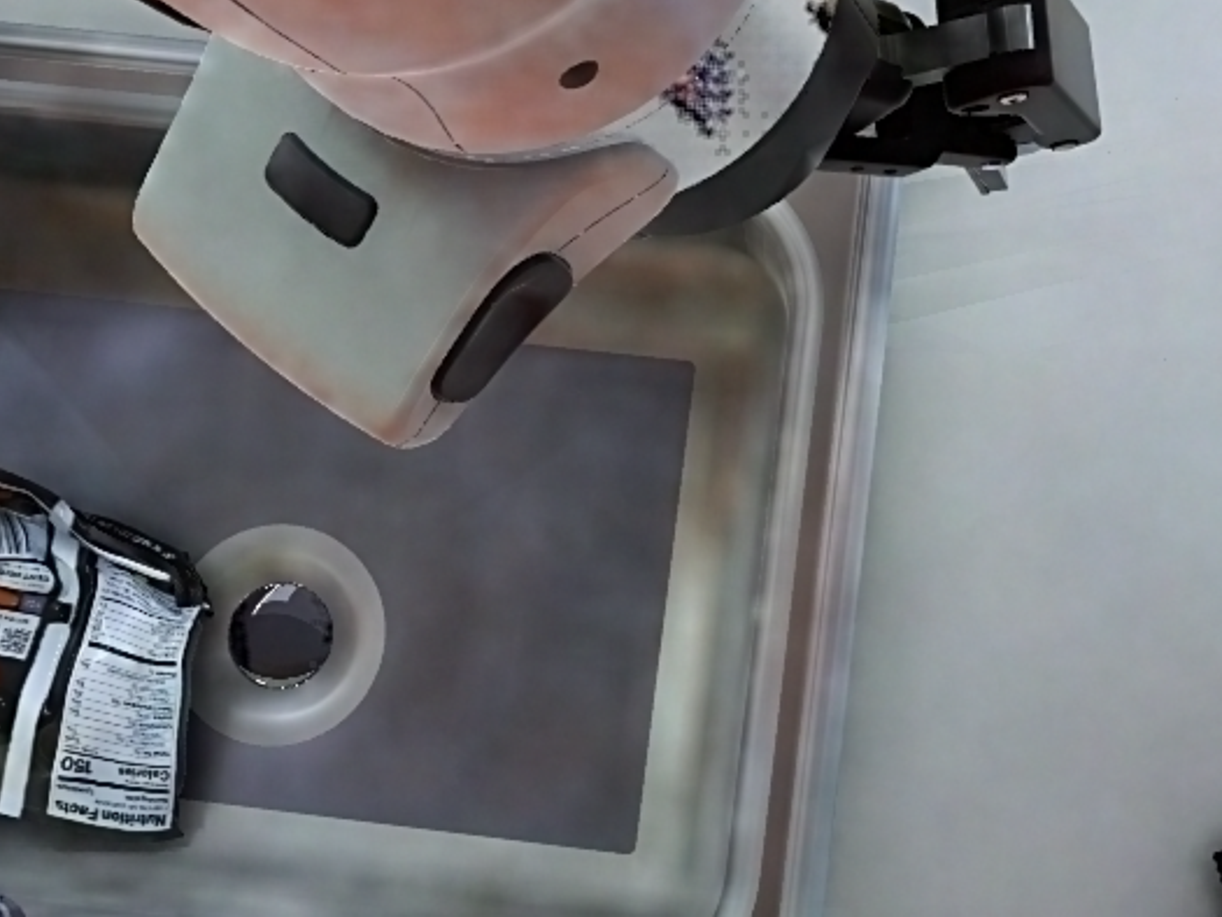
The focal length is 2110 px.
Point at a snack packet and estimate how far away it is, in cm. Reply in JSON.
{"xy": [91, 608], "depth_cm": 85.0}
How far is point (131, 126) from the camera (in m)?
0.807
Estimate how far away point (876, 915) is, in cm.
73.5
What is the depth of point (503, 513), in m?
0.880
